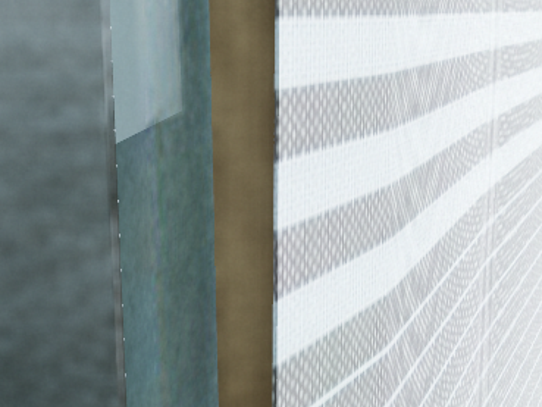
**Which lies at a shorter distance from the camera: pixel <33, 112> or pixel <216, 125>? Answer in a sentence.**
From the camera's viewpoint, the closer of pixel <33, 112> and pixel <216, 125> is pixel <216, 125>.

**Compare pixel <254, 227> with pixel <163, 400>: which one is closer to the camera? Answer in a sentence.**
In this photo, of pixel <254, 227> and pixel <163, 400>, the one closer to the camera is pixel <254, 227>.

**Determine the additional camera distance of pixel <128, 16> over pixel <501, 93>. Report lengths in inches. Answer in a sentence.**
The front-to-back separation from pixel <501, 93> back to pixel <128, 16> is 46.5 inches.

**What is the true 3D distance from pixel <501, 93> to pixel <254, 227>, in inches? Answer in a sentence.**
The estimated distance from pixel <254, 227> to pixel <501, 93> is 8.7 inches.

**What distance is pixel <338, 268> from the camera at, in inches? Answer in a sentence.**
The range from the camera to pixel <338, 268> is 9.3 inches.

